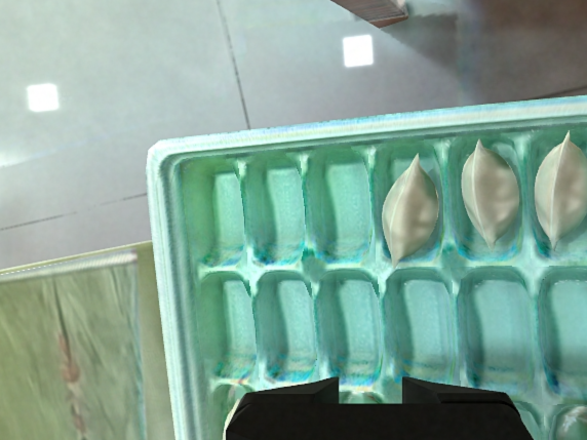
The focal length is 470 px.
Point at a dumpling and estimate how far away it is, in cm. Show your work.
Location: (494, 191)
Opposite edges: (477, 141), (501, 236)
Span in pixels = sqrt((501 - 477)^2 + (236 - 141)^2) = 98 px
Real span ≈ 4.5 cm
Depth = focal length * real span / span in pixels = 470 * 4.5 / 98 = 21.6 cm
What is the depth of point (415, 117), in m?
0.208
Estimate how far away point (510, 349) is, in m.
0.232
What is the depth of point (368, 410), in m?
0.115
